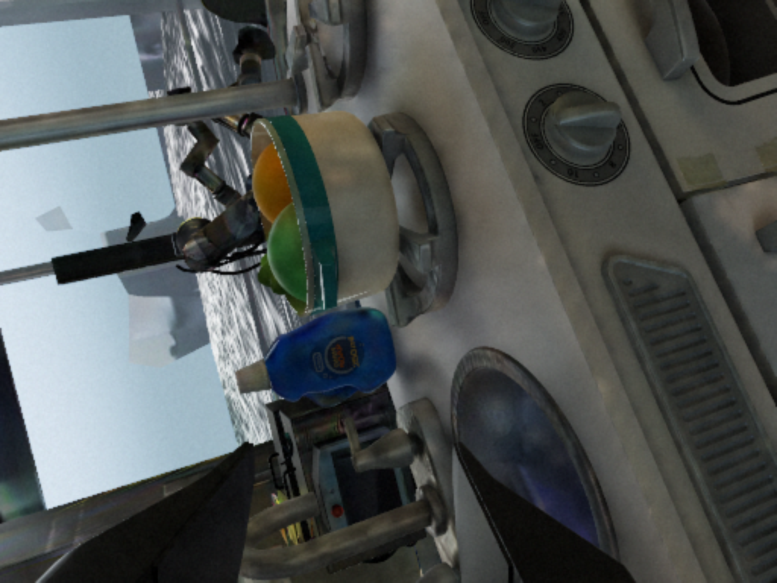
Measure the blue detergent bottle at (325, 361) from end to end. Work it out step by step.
Real size: about 10.2 cm
Edges: (270, 382), (391, 337)
Size in the image = sqrt((391 - 270)^2 + (382 - 337)^2) = 129 px
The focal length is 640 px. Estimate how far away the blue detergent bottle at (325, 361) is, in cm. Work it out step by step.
Distance = focal length * real size / size in the image = 640 * 10.2 / 129 = 50.6 cm
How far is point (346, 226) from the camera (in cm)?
34.9
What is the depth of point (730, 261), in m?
0.31
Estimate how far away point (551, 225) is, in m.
0.29
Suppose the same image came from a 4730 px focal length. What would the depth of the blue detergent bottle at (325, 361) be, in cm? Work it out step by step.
Distance = focal length * real size / size in the image = 4730 * 10.2 / 129 = 374.0 cm
